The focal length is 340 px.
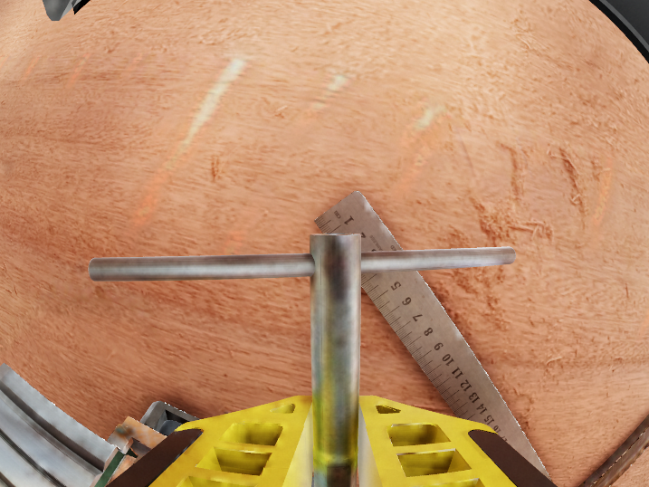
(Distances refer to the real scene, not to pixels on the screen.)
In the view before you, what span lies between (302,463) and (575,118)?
0.226 metres

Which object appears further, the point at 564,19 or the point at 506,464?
the point at 564,19

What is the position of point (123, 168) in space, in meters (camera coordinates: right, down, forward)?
(-0.120, -0.044, 0.178)

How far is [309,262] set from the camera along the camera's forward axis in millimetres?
74

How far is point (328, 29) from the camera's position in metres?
0.171

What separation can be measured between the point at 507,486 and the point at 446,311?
140 millimetres

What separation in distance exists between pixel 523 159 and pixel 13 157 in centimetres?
35.4

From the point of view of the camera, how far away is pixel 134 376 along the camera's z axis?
177 mm

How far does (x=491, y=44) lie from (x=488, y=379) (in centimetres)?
19.5

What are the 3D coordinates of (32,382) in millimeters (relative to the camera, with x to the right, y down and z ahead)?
(-222, 105, 179)

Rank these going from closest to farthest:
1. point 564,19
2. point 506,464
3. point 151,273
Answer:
1. point 506,464
2. point 151,273
3. point 564,19

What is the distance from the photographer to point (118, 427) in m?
0.139

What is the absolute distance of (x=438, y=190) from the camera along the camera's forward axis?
0.558 ft

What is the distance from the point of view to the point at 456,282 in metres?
0.170

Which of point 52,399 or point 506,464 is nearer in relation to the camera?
point 506,464

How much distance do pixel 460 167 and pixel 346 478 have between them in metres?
0.154

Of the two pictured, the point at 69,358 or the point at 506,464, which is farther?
the point at 69,358

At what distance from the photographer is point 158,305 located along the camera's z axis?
0.177 metres

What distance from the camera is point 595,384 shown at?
0.166m

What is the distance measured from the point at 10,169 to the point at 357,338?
0.932 ft

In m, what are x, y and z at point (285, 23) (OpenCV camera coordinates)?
(-0.023, -0.128, 0.172)

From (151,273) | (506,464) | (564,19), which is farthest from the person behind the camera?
(564,19)

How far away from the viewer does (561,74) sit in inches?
6.40
